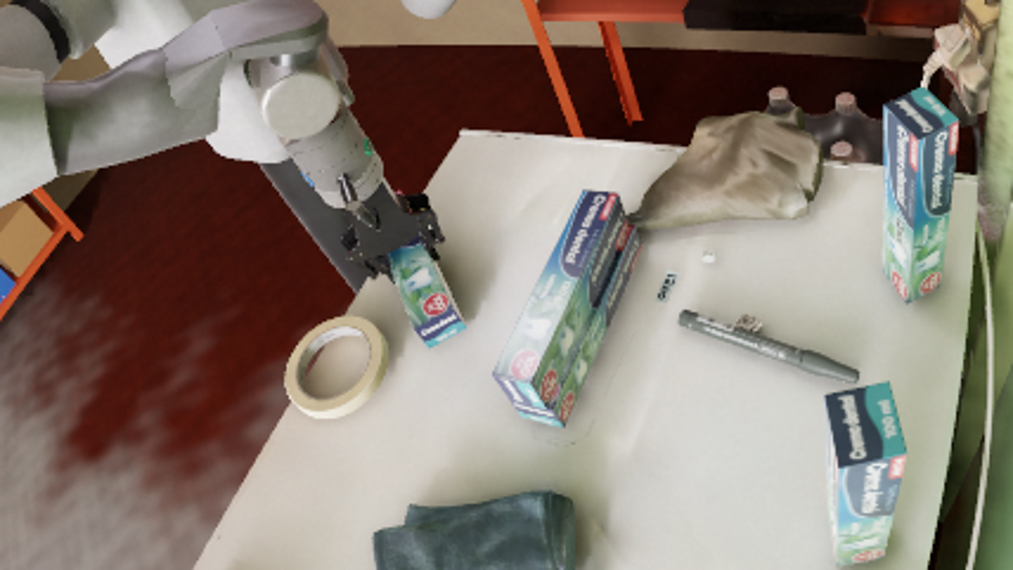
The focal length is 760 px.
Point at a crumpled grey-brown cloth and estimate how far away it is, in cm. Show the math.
Position in the image: (789, 164)
Opposite edges: (662, 172), (823, 161)
Size in pixels = √((823 - 662)² + (172 - 161)²) = 161 px
True size ≈ 14.4 cm
Distance from the camera = focal length × true size / size in pixels = 760 × 14.4 / 161 = 68.0 cm
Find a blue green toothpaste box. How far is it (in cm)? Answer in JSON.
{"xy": [429, 306], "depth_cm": 64.9}
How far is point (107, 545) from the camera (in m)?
1.637
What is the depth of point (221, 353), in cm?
202.7
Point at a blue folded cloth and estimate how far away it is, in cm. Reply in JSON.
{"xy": [521, 528], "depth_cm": 48.8}
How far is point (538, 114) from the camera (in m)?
2.370
